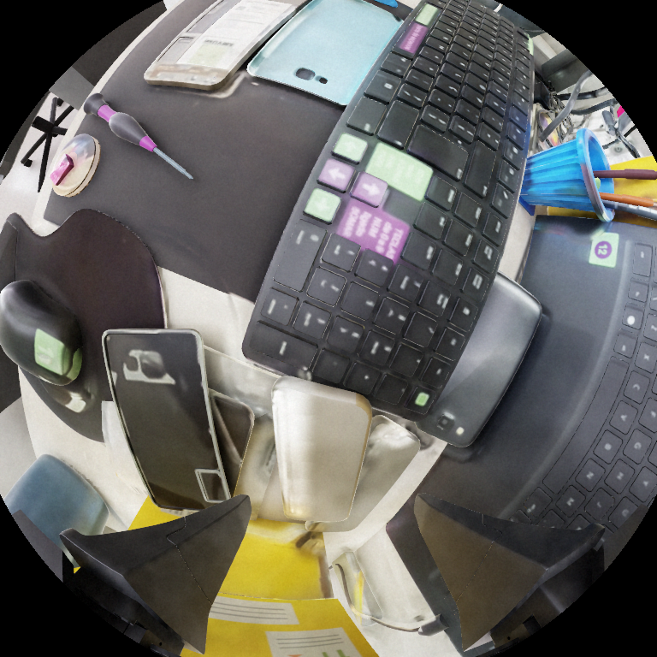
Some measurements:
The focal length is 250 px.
[request] Could you tell me how far apart pixel column 292, row 331 and the blue pen cup at column 556, row 187 really are?
[reply] 21.6 centimetres
[request] Quick one: depth of the black keyboard at column 381, row 204?
[reply] 12.2 centimetres
[request] Estimate how far the black keyboard at column 381, row 204 lies from the black computer mouse at column 50, row 332 in the physical scene.
[reply] 22.1 centimetres
[request] Estimate how far from the lens the black computer mouse at column 50, row 332 is.
[reply] 9.2 centimetres
[request] From where this photo was taken, how far away is the black phone back cover at column 176, row 455?
[reply] 13.1 centimetres
